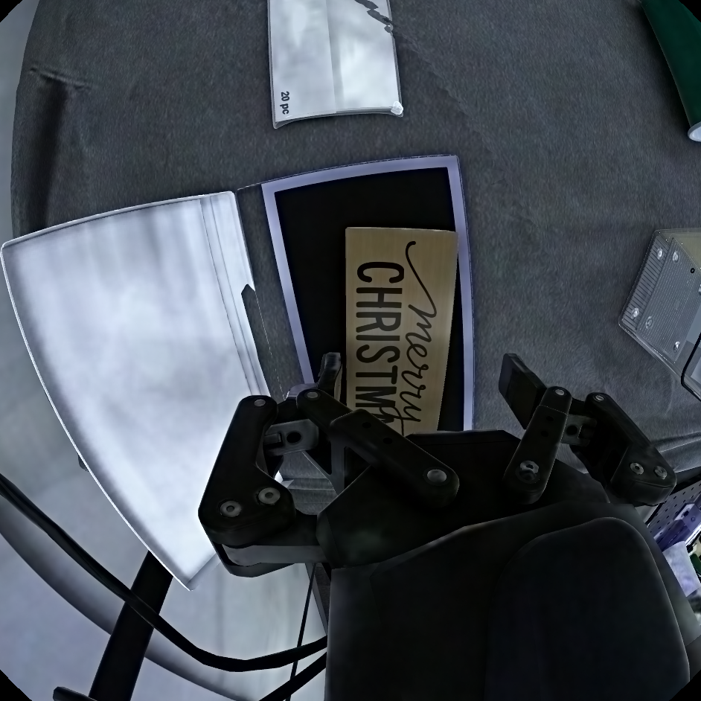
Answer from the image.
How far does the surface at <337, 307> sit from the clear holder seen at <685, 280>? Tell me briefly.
Looks like 8.4 inches.
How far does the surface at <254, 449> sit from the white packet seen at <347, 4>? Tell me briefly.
Looks like 8.4 inches.
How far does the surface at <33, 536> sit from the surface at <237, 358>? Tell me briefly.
Looks like 9.9 inches.
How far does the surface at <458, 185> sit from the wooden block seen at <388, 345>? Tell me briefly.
Looks like 3.6 inches.
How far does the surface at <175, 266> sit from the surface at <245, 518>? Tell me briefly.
Looks like 4.9 inches.
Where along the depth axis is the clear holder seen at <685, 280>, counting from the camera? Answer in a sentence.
It's about 4.7 inches away.
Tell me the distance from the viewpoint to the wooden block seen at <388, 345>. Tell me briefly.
Around 6.3 inches.
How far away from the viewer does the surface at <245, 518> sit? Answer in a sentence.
The camera is 2.6 inches from the surface at <245, 518>.
